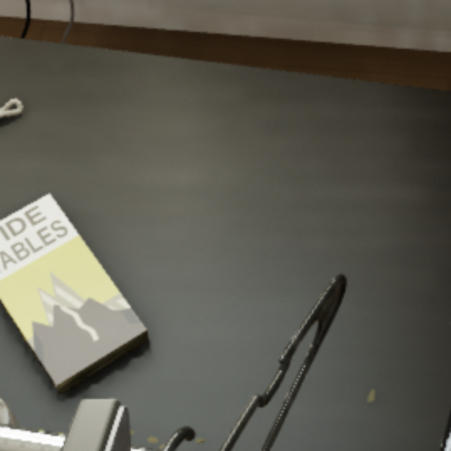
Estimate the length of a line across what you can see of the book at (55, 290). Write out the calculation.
Actual span ~ 9.0 cm
Edge pixels: (12, 319), (98, 263)
Apparent span = sqrt((98 - 12)**2 + (319 - 263)**2) = 103 px
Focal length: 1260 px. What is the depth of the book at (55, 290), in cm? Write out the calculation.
Distance from the camera = focal length * actual span / apparent span = 1260 * 9.0 / 103 = 110.1 cm
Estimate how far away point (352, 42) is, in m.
1.91
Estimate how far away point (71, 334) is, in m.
1.11
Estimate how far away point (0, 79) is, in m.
1.29
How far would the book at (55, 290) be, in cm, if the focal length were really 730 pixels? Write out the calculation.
Distance from the camera = focal length * actual span / apparent span = 730 * 9.0 / 103 = 63.8 cm
